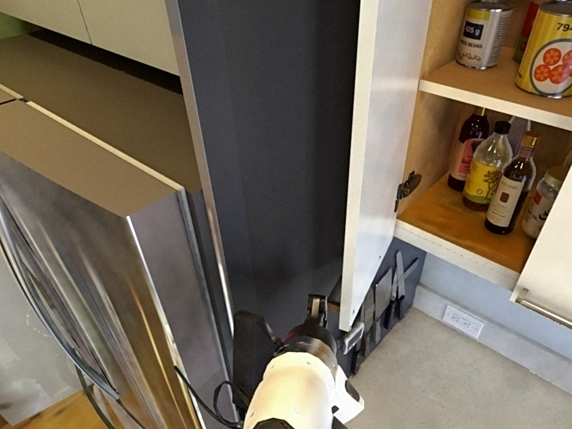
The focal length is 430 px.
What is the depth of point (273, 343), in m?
0.560
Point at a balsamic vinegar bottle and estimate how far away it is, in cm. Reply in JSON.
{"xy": [506, 209], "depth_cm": 86.9}
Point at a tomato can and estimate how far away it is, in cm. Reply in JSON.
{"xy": [565, 61], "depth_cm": 65.3}
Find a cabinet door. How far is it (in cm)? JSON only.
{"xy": [385, 61], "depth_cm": 51.7}
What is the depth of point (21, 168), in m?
0.588
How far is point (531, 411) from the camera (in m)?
1.204
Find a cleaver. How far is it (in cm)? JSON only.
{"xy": [385, 286], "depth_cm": 114.6}
